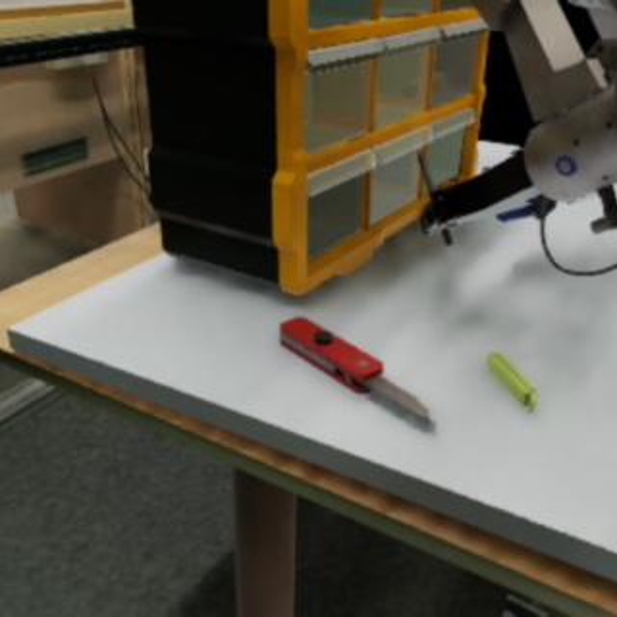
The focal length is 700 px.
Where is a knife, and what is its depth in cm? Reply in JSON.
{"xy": [359, 380], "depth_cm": 47.3}
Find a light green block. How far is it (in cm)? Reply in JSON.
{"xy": [517, 384], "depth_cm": 47.1}
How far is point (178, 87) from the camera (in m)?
0.572
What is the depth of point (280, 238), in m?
0.562
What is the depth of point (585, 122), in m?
0.413
